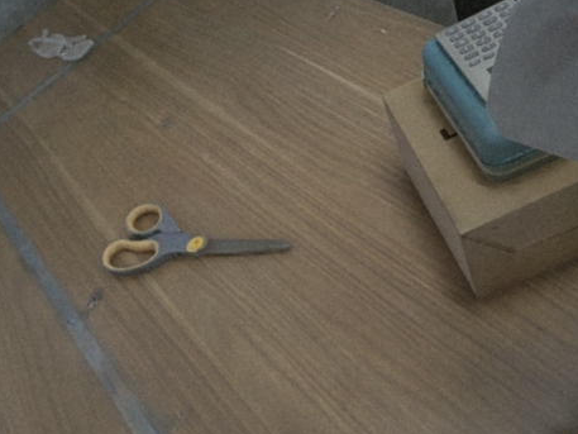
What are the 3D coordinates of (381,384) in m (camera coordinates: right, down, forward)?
(0.066, 0.118, 0.435)

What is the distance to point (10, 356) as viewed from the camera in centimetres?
59.4

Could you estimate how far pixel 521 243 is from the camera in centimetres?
40.5

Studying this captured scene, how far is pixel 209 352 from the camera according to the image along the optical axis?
50.8 cm

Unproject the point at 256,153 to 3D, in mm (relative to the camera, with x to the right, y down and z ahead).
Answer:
(-33, -64, 637)

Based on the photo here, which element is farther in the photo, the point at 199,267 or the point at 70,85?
the point at 70,85

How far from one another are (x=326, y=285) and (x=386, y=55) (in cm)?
27.8

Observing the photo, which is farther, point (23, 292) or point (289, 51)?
point (289, 51)

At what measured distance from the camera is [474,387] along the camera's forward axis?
1.339 feet

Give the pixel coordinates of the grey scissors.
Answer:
[168, 241]

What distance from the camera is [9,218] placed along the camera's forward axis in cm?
73.4

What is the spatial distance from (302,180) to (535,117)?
1.245 feet

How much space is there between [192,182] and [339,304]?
0.772ft

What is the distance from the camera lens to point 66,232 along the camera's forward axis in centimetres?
67.7

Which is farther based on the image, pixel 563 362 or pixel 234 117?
pixel 234 117

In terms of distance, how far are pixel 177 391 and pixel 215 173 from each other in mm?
236

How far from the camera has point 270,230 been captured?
56.5cm

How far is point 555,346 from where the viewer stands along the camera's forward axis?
0.405 metres
